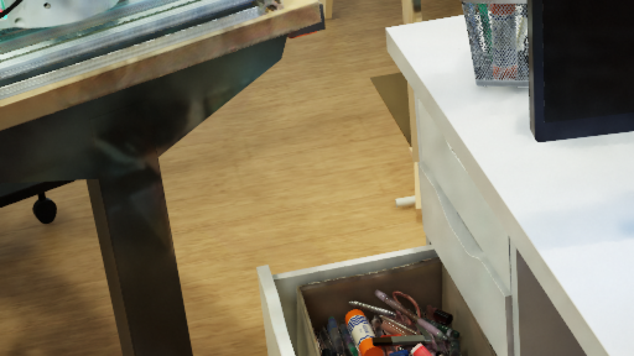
So how far away from us is the glue stick located at x=357, y=331 in this picture?
1.53 m

Distance from the silver pen located at x=378, y=310 to the open drawer located at x=271, y=292?
0.15 m

Checking: how far is the mauve pen located at x=425, y=325 from my camera right now?
1.52 m

What's the camera's distance to the silver pen located at x=378, y=310?
1.57 m

Looking at this photo, would you say the spot at x=546, y=298 is nearer to the camera than the spot at x=602, y=341?
No

